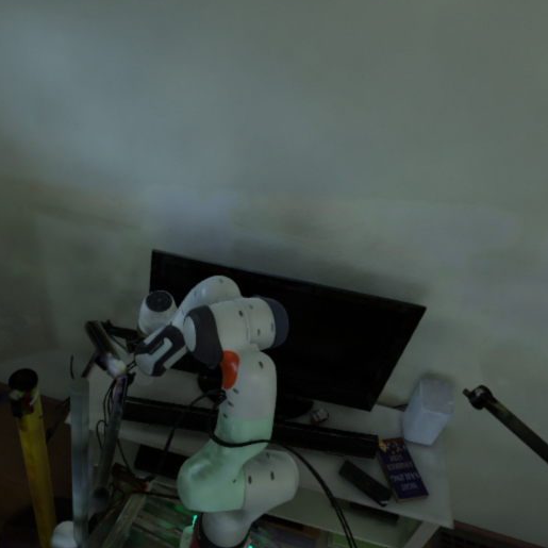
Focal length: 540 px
### The purple book at pixel 399,469 — depth?
About 5.9 feet.

### The black speaker at pixel 301,431 — depth?
About 5.8 feet.

### The black remote at pixel 352,470 — depth?
About 5.8 feet.

### The surface at 288,229 — depth?
About 5.2 feet.

### The surface at 495,371 — depth?
About 6.0 feet.

### The surface at 171,519 — depth?
About 4.8 feet.

